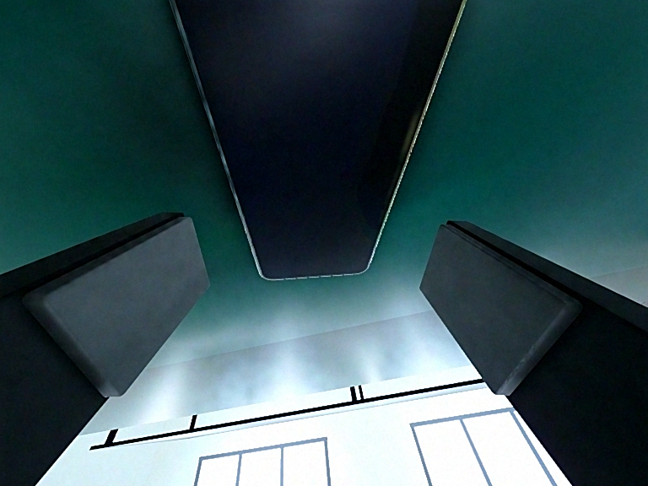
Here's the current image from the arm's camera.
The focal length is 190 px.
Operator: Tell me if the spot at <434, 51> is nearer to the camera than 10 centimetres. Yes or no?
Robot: yes
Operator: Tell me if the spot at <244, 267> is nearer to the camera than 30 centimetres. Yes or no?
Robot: yes
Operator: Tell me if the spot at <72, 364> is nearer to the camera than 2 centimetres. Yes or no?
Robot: no
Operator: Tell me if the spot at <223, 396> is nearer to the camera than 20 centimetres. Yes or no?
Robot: no
